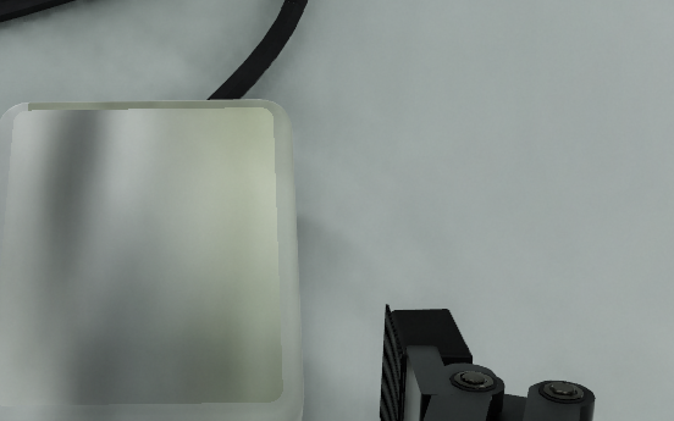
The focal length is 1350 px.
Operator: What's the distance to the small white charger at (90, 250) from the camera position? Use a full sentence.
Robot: Relative to the camera, the small white charger at (90, 250) sits at a depth of 19.1 centimeters.
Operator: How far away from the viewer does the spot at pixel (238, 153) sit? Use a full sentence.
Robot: The scene depth at the spot at pixel (238, 153) is 20.1 centimeters.
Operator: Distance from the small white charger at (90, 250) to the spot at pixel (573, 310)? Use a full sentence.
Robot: Taking depth into account, the spot at pixel (573, 310) and the small white charger at (90, 250) are 8.3 centimeters apart.
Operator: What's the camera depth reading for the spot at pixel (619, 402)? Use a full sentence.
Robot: The distance from the camera to the spot at pixel (619, 402) is 21.9 centimeters.
